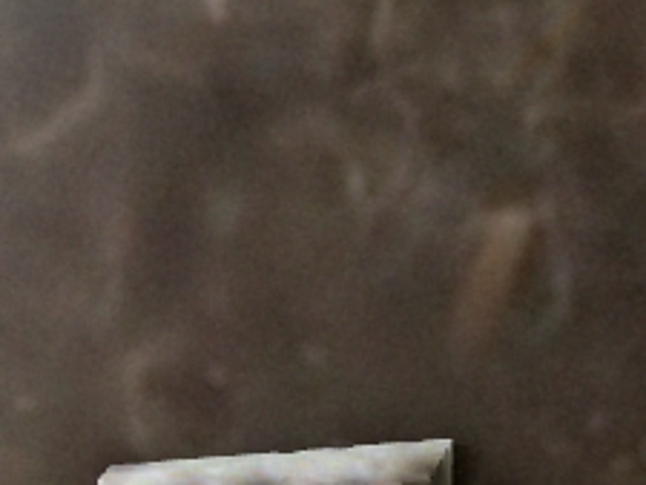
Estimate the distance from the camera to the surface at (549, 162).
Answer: 15.4 cm
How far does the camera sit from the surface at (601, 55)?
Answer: 15.3 cm
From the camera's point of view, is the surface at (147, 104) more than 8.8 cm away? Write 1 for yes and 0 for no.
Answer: 1
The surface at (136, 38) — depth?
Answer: 14.8 cm
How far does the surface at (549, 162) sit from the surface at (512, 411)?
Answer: 2.9 cm
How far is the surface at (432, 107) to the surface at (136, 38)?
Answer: 3.3 cm
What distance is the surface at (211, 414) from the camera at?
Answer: 15.4 cm
